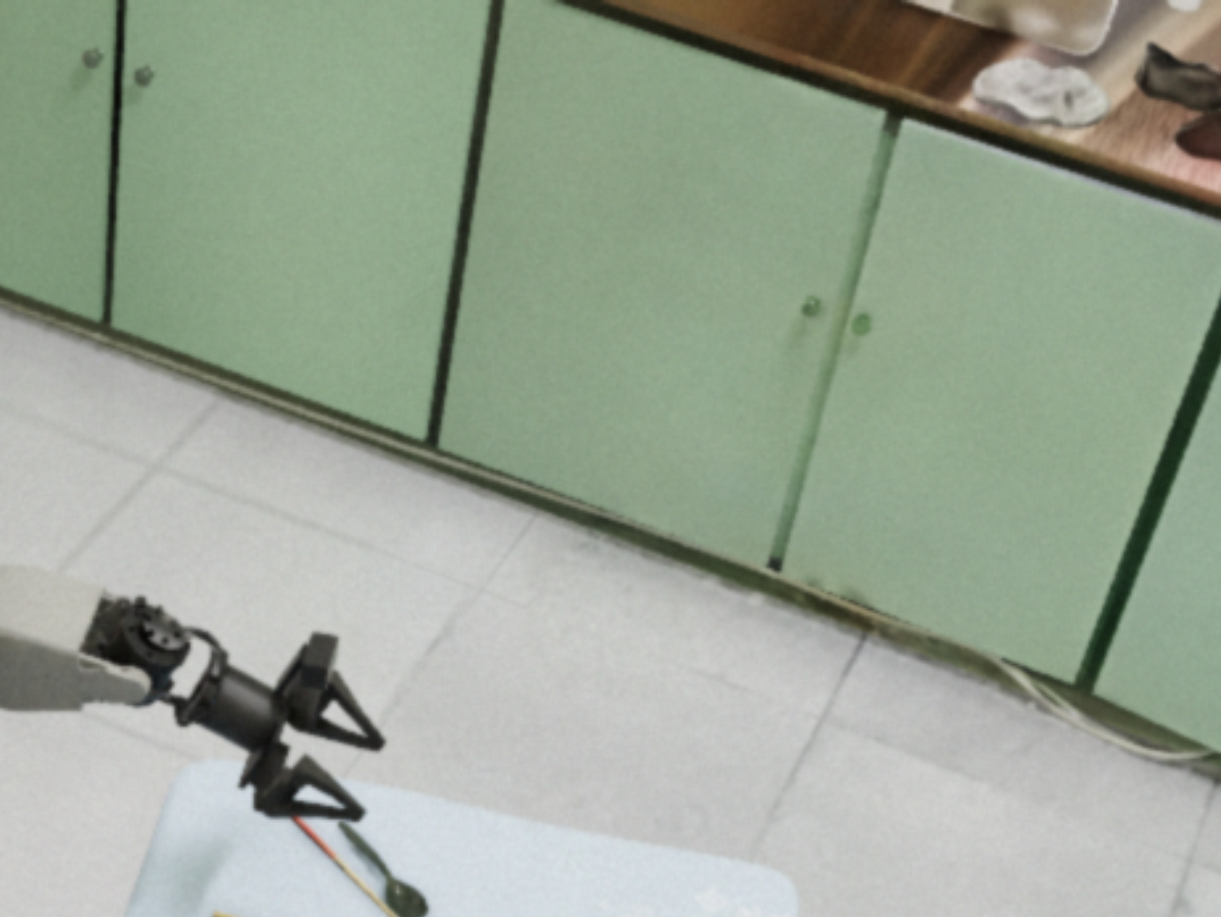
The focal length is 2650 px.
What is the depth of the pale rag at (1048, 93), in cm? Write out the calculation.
Physical size ≈ 15.6 cm
Edge pixels: (975, 79), (1109, 105)
Size in pixels = √((1109 - 975)² + (105 - 79)²) = 136 px
Distance = focal length · physical size / size in pixels = 2650 · 15.6 / 136 = 304.0 cm
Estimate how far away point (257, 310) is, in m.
3.627
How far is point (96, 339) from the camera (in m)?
3.794
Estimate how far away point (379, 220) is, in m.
3.456
